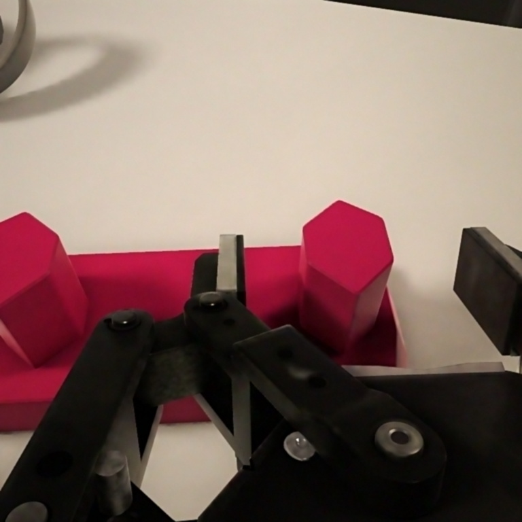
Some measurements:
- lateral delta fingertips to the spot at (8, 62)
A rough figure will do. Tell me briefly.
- About 15 cm left, I think.
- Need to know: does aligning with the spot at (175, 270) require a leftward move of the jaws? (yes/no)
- yes
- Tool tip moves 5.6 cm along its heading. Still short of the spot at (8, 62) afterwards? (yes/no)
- yes
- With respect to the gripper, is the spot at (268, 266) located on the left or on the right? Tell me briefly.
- left
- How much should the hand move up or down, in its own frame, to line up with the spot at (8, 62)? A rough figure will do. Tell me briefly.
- Move the gripper 5 cm up.
